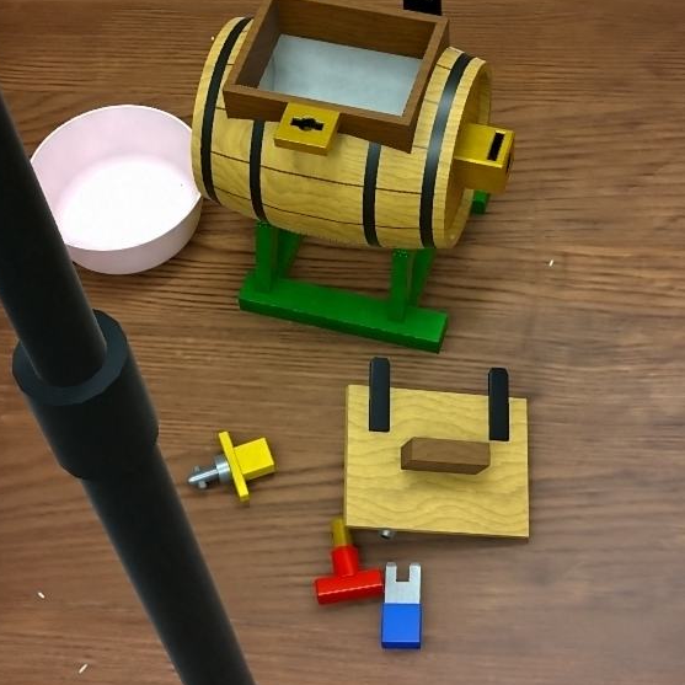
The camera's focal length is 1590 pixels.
line length the churn seen at (268, 110) to the blue forked pin seen at (401, 594) (centimetres): 28.2
camera range to the blue forked pin seen at (401, 594) (centimetres): 90.0
the churn seen at (268, 110) depth (from camera) (centimetres): 88.1
